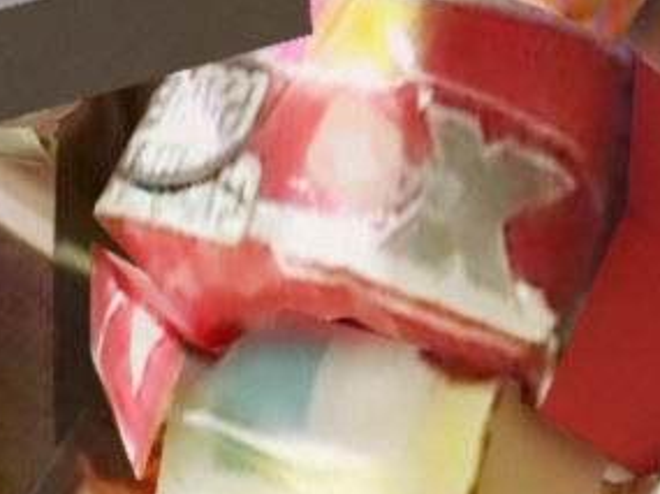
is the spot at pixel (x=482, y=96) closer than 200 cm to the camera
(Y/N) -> Y.
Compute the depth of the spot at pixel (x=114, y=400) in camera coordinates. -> Depth: 100.0 cm.
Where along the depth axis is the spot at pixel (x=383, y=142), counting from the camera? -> Roughly 90.6 cm from the viewpoint.
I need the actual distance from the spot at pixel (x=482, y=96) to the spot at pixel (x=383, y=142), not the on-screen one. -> Straight line: 3.6 cm.
